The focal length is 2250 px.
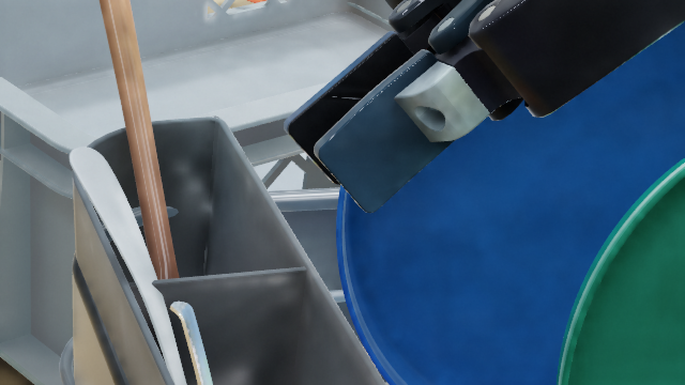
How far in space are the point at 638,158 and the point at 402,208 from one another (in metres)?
0.087

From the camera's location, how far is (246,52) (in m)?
1.224

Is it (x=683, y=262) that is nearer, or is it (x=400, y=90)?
(x=400, y=90)

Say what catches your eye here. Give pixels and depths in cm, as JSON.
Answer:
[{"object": "brown wooden utensil", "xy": [123, 17], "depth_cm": 77.5}, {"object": "silver spoon", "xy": [189, 320], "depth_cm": 58.9}, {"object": "metal spoon", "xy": [89, 171], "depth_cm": 68.1}]

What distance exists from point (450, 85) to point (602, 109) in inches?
10.57

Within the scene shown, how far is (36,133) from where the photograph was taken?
0.844 meters

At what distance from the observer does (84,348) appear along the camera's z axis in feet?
2.404

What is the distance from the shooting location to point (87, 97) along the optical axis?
115.1 centimetres

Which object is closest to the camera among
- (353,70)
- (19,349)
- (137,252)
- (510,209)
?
(353,70)

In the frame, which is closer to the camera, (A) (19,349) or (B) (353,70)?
(B) (353,70)

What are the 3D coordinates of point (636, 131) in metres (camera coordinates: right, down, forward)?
(0.104, -0.022, 0.797)

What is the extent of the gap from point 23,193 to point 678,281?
29.0 cm

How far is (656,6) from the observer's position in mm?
511

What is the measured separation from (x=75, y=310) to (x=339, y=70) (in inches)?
19.29

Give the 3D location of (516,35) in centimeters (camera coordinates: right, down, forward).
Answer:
(4.0, -3.6, 51.7)

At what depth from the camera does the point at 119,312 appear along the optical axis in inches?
26.88

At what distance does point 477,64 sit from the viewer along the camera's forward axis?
53.1 centimetres

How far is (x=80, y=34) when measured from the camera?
3.804ft
